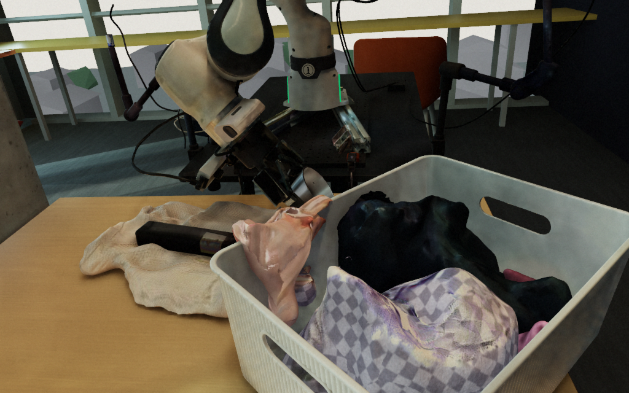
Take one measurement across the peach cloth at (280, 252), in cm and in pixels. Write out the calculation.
Physical size ~ 8.4 cm
Opposite edges: (235, 239), (306, 260)
Size in pixels = sqrt((306 - 235)**2 + (260 - 239)**2) = 74 px
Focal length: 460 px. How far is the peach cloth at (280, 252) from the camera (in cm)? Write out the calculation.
Depth = focal length * physical size / size in pixels = 460 * 8.4 / 74 = 52.2 cm
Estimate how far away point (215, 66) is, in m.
0.721
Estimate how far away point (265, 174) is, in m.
0.749
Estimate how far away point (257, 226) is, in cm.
49.4
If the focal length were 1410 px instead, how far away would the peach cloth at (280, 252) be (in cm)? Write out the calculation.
Depth = focal length * physical size / size in pixels = 1410 * 8.4 / 74 = 160.1 cm
